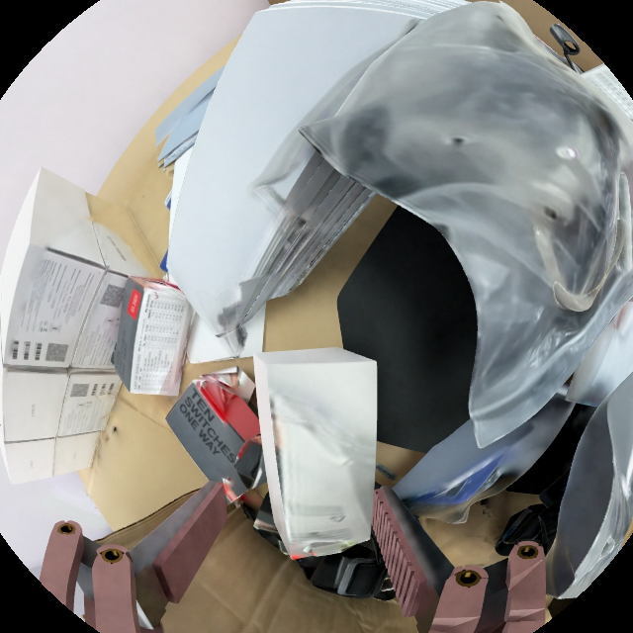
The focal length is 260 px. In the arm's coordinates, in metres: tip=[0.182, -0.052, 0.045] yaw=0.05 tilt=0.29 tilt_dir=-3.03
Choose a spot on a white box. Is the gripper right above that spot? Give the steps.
White box: pixel (71, 261)
Going straight down, the gripper lands at: (317, 473)
Offset right in the image ≈ -0.186 m
Offset up in the image ≈ 0.131 m
Image right, in the arm's axes = (cos(yaw), sin(yaw)) = (cos(0.05), sin(0.05)) = (0.999, 0.050)
Image up, in the arm's axes = (-sin(yaw), cos(yaw)) = (-0.050, 0.999)
Move = offset right × image right + offset up × image up = -0.186 × (0.999, 0.050) + 0.131 × (-0.050, 0.999) = (-0.192, 0.122) m
New position = tip + move = (0.182, -0.052) + (-0.192, 0.122) = (-0.010, 0.070) m
Length of the move = √((-0.192)² + 0.122²) = 0.227 m
Lined up (within 0.02 m)? 0.227 ≥ 0.02, so no
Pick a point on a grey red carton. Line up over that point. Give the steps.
Grey red carton: pixel (144, 309)
Going straight down, the gripper lands at: (317, 473)
Offset right in the image ≈ -0.152 m
Offset up in the image ≈ 0.100 m
Image right, in the arm's axes = (cos(yaw), sin(yaw)) = (cos(0.05), sin(0.05)) = (0.999, 0.050)
Image up, in the arm's axes = (-sin(yaw), cos(yaw)) = (-0.050, 0.999)
Move = offset right × image right + offset up × image up = -0.152 × (0.999, 0.050) + 0.100 × (-0.050, 0.999) = (-0.157, 0.092) m
New position = tip + move = (0.182, -0.052) + (-0.157, 0.092) = (0.025, 0.040) m
Length of the move = √((-0.157)² + 0.092²) = 0.182 m
Already lined up (within 0.02 m)? 0.182 ≥ 0.02, so no
